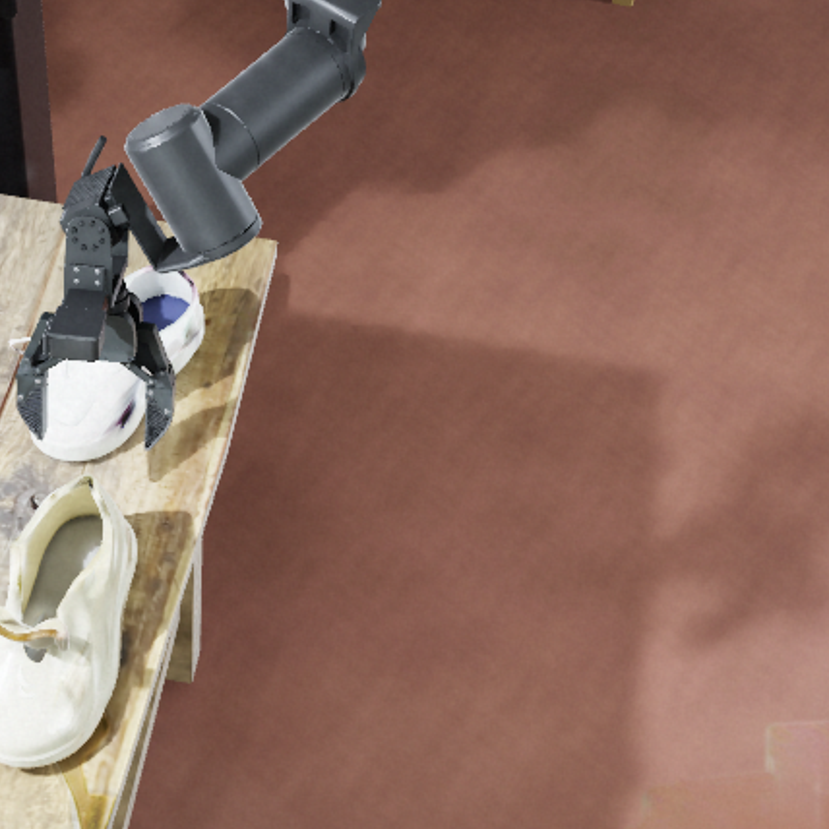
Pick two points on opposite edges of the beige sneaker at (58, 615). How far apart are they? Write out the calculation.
Actual span ≈ 27.6 cm
Opposite edges: (34, 766), (82, 474)
Span in pixels = √((82 − 34)² + (766 − 474)²) = 296 px
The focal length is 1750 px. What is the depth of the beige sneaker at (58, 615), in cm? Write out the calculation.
Depth = focal length × actual span / span in pixels = 1750 × 27.6 / 296 = 163.2 cm
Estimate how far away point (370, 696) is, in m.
2.676
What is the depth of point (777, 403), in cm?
315.9
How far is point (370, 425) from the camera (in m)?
3.000
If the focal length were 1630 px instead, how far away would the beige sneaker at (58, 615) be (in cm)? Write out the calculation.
Depth = focal length × actual span / span in pixels = 1630 × 27.6 / 296 = 152.0 cm
